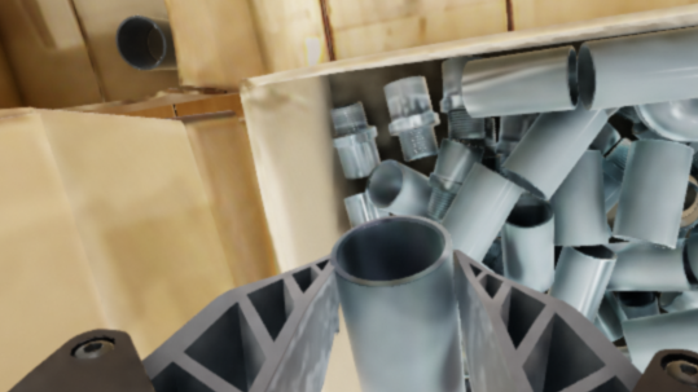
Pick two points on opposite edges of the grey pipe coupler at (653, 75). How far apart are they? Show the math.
Actual span ≈ 2.7 cm
Opposite edges: (648, 33), (657, 102)
Span in the image = sqrt((657 - 648)^2 + (102 - 33)^2) = 70 px
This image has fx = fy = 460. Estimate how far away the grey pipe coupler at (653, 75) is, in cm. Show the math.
Distance = focal length * actual span / span in the image = 460 * 2.7 / 70 = 17.7 cm
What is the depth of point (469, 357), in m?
0.092
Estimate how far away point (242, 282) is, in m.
0.200
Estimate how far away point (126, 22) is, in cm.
24.1
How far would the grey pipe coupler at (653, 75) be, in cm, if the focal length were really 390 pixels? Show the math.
Distance = focal length * actual span / span in the image = 390 * 2.7 / 70 = 15.0 cm
